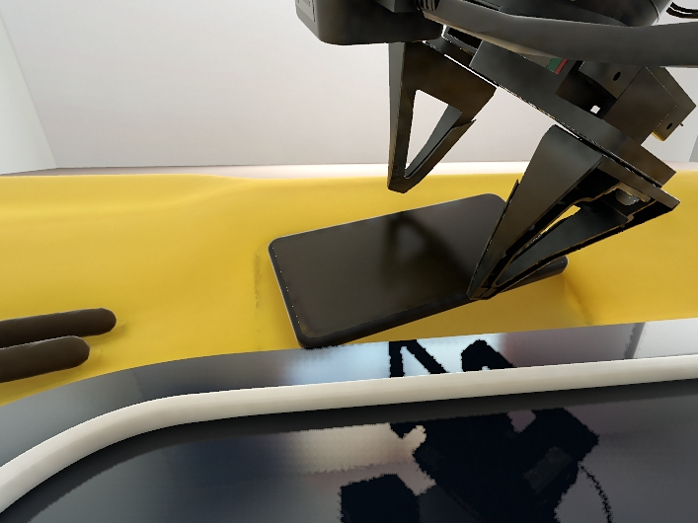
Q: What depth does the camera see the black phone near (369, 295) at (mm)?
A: Relative to the camera, the black phone near (369, 295) sits at a depth of 173mm.
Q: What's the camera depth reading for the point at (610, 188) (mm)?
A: Relative to the camera, the point at (610, 188) sits at a depth of 102mm.
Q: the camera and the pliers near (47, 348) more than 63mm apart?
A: yes
